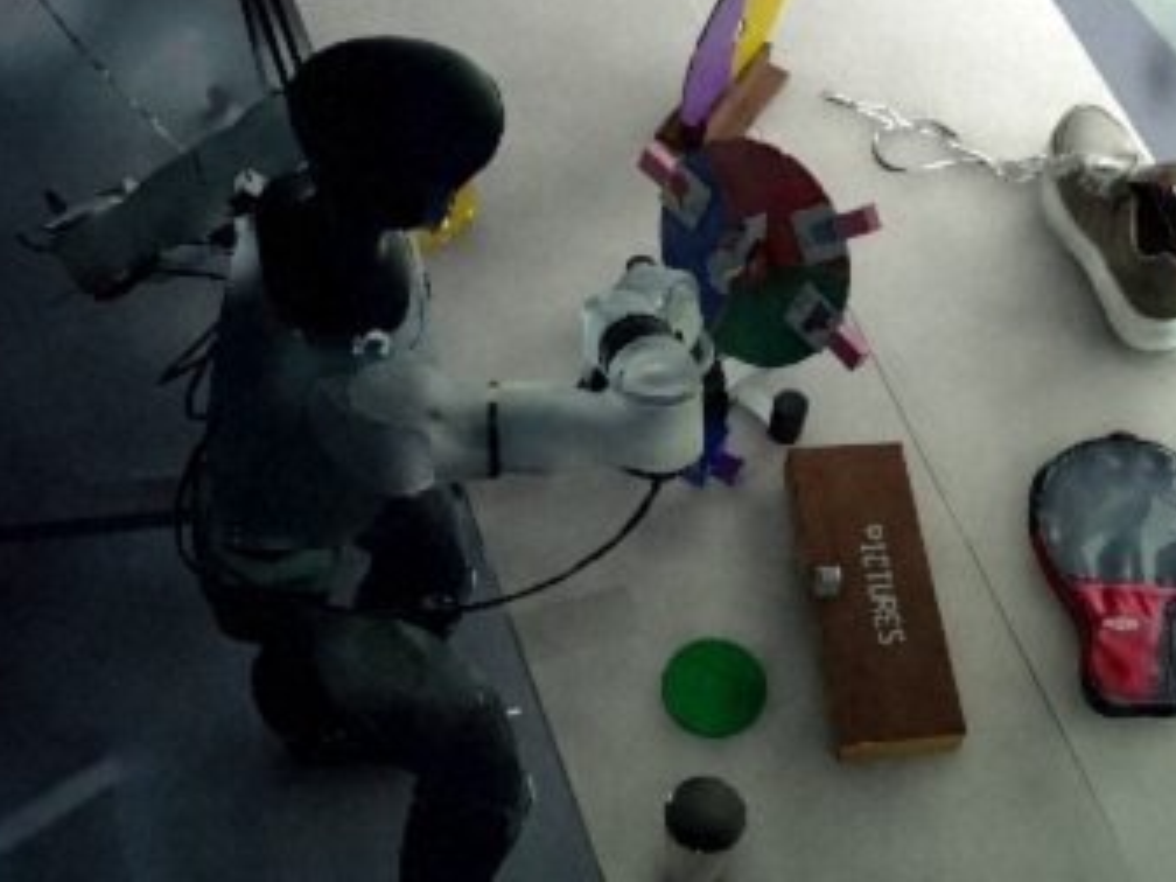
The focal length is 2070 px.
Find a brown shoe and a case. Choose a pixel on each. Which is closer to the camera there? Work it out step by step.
Brown shoe: pixel (1111, 215), depth ≈ 198.8 cm
Case: pixel (862, 652), depth ≈ 168.5 cm
Compare the depths: 168.5 < 198.8
Answer: case
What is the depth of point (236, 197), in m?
1.595
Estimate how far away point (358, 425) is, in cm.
141.8
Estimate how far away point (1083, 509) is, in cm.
183.6
